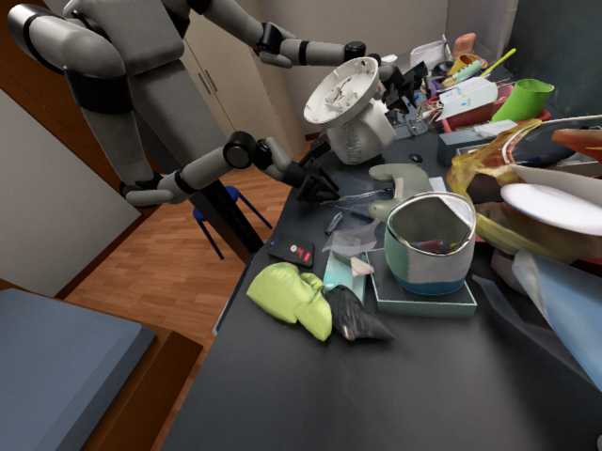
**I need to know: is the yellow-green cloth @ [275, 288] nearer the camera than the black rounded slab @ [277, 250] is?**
yes

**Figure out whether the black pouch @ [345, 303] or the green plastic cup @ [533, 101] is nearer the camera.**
It looks like the black pouch is nearer.

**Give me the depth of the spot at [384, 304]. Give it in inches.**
Roughly 12.1 inches from the viewpoint.

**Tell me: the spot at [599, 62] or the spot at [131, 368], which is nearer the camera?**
That would be the spot at [599, 62].

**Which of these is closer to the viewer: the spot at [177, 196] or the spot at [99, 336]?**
Should be the spot at [177, 196].

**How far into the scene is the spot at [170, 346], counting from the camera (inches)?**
The camera is 41.3 inches from the spot at [170, 346].

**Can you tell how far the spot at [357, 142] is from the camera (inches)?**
I'd estimate 21.2 inches.

